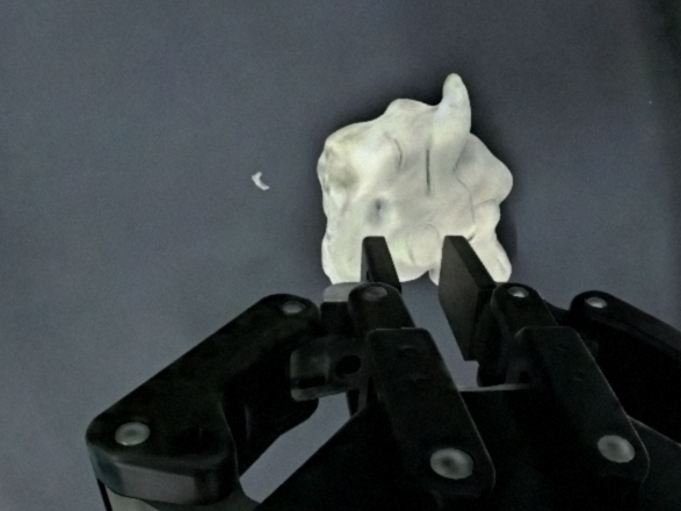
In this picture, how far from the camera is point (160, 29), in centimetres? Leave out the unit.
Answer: 18.1
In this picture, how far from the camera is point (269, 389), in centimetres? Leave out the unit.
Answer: 12.0
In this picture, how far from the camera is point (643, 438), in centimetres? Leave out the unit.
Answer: 8.1
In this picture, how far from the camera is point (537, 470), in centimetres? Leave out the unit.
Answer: 7.5
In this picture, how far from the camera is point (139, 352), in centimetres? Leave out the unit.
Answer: 23.5
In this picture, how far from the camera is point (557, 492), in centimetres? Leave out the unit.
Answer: 7.0
